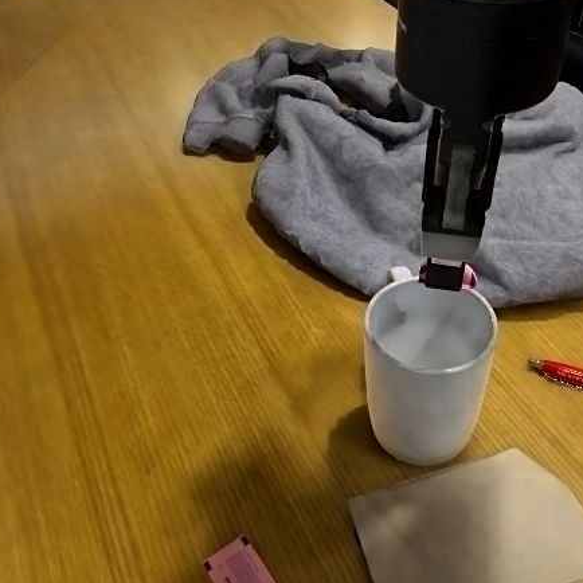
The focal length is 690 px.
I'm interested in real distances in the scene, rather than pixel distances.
The segment joining the spot at column 513, row 16 and the spot at column 328, row 441 has a length of 0.37 meters.
From the viewpoint of this photo, the white mug at column 427, row 347 is 0.54 meters away.
The brown napkin at column 431, row 574 sits 0.46 meters from the camera.
